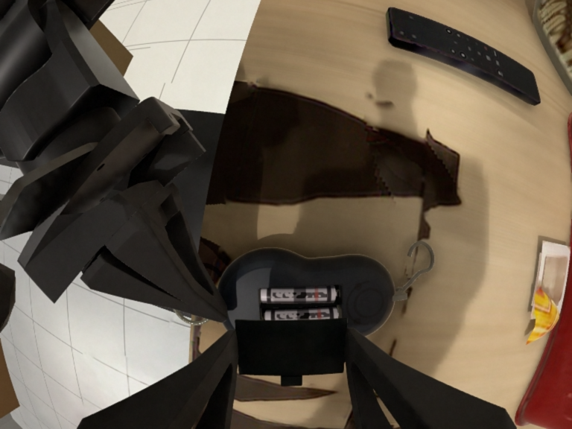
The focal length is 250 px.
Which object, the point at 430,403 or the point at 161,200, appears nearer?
the point at 430,403

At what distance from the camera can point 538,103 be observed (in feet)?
0.496

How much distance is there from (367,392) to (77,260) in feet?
0.410

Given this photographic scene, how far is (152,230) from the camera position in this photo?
0.082 m

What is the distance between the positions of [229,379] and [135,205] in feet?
0.247

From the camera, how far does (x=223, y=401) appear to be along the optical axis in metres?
0.076

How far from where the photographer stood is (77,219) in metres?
0.075

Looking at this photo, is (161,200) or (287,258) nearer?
(161,200)

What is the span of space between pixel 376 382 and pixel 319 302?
7.9 cm

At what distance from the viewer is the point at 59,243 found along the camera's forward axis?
0.073 meters

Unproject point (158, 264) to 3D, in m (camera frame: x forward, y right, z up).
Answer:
(0.089, -0.050, -0.019)

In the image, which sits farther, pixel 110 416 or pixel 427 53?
pixel 427 53

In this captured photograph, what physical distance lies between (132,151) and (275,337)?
102mm

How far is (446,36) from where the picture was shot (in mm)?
153

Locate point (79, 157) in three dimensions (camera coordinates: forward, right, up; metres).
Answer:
(0.062, -0.067, 0.019)

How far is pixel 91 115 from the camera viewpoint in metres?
0.077

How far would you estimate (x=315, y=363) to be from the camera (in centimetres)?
10.0
